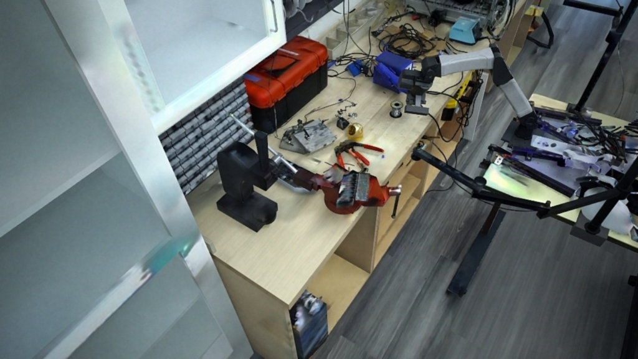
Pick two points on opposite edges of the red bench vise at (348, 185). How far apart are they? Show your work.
Real size ≈ 17.1 cm
Endpoints: (339, 214), (353, 170)
Apparent size = √((353 − 339)² + (214 − 170)²) = 46 px
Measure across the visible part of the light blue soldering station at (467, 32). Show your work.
Real size ≈ 18.1 cm
Endpoints: (449, 31), (482, 34)
Apparent size = √((482 − 449)² + (34 − 31)²) = 33 px
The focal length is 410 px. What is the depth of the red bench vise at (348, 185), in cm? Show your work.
Depth = focal length × real size / apparent size = 410 × 17.1 / 46 = 152.4 cm
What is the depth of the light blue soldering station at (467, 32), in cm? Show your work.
Depth = focal length × real size / apparent size = 410 × 18.1 / 33 = 224.9 cm
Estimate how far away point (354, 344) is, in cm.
208.6
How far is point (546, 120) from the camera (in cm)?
179.1
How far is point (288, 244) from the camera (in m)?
1.401
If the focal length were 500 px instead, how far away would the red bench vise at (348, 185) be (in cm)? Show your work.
Depth = focal length × real size / apparent size = 500 × 17.1 / 46 = 185.9 cm
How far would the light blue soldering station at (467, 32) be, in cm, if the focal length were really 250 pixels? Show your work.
Depth = focal length × real size / apparent size = 250 × 18.1 / 33 = 137.1 cm
